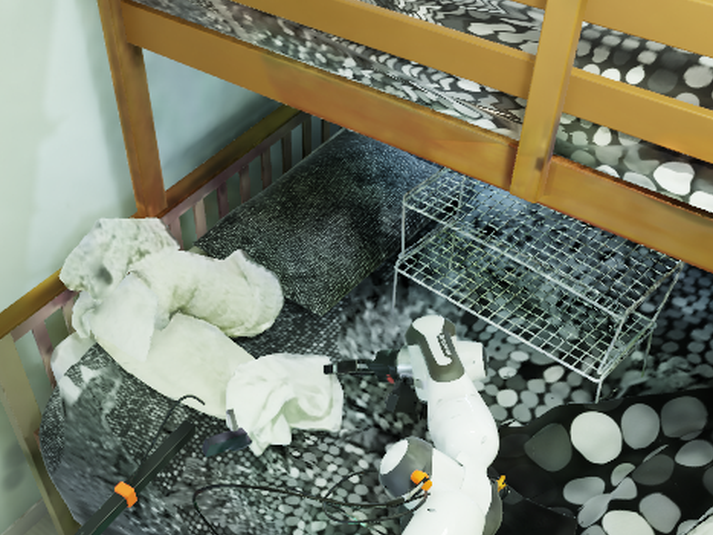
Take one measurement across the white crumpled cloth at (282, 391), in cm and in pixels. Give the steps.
Physical size ~ 17.6 cm
Edge pixels: (271, 354), (293, 429)
Size in pixels = sqrt((293 - 271)**2 + (429 - 354)**2) = 78 px
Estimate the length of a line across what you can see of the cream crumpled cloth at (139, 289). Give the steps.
Physical size ~ 45.6 cm
Edge pixels: (70, 253), (231, 337)
Size in pixels = sqrt((231 - 70)**2 + (337 - 253)**2) = 182 px
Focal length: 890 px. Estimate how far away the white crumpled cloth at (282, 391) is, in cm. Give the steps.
Depth = focal length * physical size / size in pixels = 890 * 17.6 / 78 = 200.8 cm
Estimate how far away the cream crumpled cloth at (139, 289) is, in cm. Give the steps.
Depth = focal length * physical size / size in pixels = 890 * 45.6 / 182 = 223.0 cm
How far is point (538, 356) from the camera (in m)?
2.139
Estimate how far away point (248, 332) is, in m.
2.168
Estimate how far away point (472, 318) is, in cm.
223.0
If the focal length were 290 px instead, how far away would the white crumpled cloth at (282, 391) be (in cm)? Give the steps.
Depth = focal length * physical size / size in pixels = 290 * 17.6 / 78 = 65.4 cm
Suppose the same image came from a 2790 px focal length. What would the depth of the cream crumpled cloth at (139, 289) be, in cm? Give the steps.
Depth = focal length * physical size / size in pixels = 2790 * 45.6 / 182 = 699.0 cm
